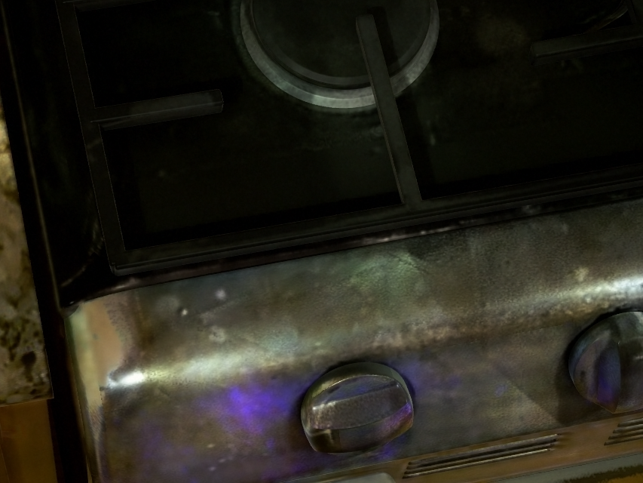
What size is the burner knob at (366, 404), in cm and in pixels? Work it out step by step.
Physical size: about 5.0 cm
Edge pixels: (303, 426), (408, 391)
Apparent size = sqrt((408 - 303)^2 + (426 - 391)^2) = 111 px
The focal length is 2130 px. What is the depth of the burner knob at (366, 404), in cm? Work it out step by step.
Depth = focal length * physical size / apparent size = 2130 * 5.0 / 111 = 95.9 cm
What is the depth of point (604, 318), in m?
0.968
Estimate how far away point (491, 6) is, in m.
1.060
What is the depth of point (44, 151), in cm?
98.0
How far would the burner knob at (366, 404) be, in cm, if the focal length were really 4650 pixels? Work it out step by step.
Depth = focal length * physical size / apparent size = 4650 * 5.0 / 111 = 209.5 cm
